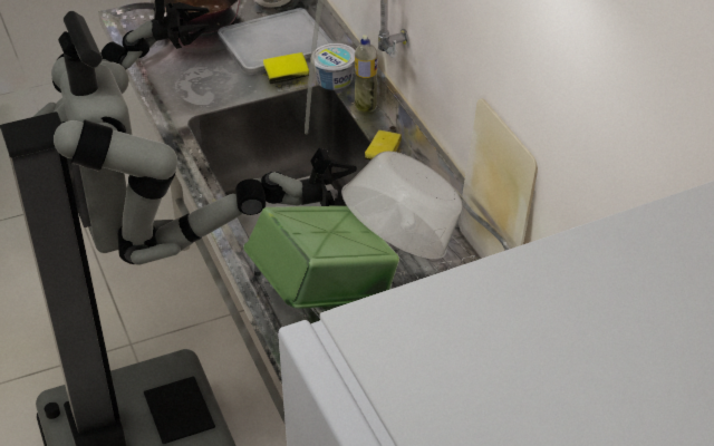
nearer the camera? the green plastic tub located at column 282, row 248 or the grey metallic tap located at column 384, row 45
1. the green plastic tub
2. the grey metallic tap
1

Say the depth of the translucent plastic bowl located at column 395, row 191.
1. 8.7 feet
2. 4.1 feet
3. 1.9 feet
1

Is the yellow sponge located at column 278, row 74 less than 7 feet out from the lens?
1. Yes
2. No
2

